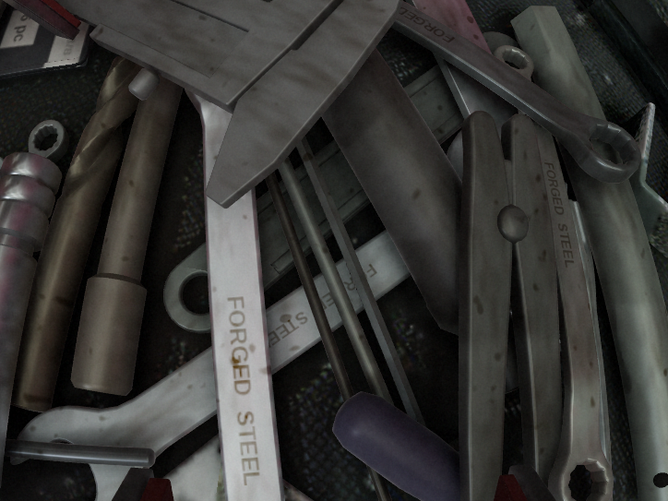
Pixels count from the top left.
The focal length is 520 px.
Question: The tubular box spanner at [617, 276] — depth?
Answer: Estimated at 150mm.

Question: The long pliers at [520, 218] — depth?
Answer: Estimated at 123mm.

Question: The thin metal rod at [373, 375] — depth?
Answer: Estimated at 137mm.

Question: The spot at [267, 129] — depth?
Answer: Estimated at 104mm.

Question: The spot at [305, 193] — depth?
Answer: Estimated at 159mm.

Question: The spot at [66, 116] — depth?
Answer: Estimated at 164mm.

